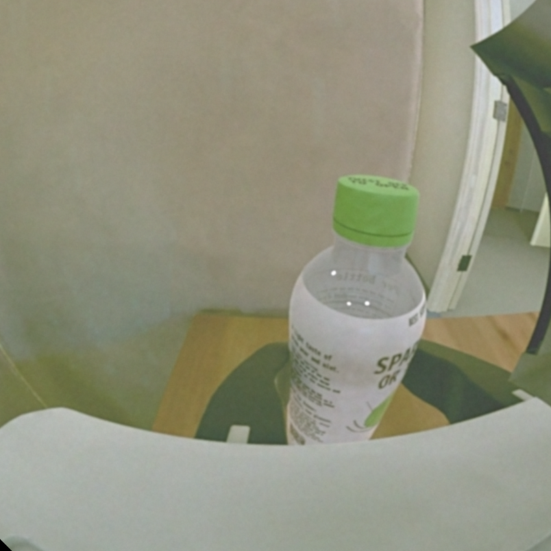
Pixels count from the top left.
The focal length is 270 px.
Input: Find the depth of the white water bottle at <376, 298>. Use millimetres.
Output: 88 mm.
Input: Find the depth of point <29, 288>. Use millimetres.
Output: 394 mm.
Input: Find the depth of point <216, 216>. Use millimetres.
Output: 329 mm.
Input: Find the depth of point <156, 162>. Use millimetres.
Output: 289 mm.
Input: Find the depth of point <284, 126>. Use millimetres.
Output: 270 mm.
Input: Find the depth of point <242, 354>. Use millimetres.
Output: 323 mm.
